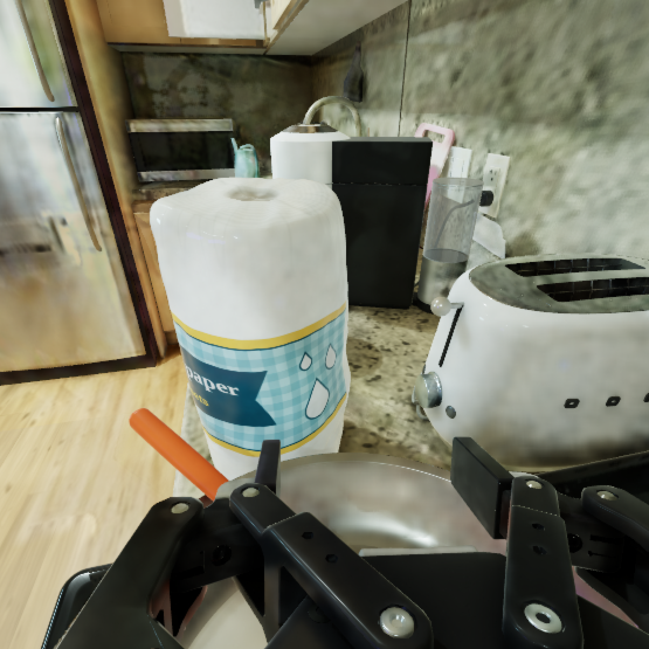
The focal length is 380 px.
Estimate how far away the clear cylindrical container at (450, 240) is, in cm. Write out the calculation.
Real span ≈ 8.0 cm
Opposite edges: (425, 236), (471, 245)
Span in pixels = √((471 - 425)² + (245 - 236)²) = 47 px
Depth = focal length · real span / span in pixels = 380 · 8.0 / 47 = 64.7 cm
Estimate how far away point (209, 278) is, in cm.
26.7
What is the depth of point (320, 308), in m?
0.30
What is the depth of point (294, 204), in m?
0.28
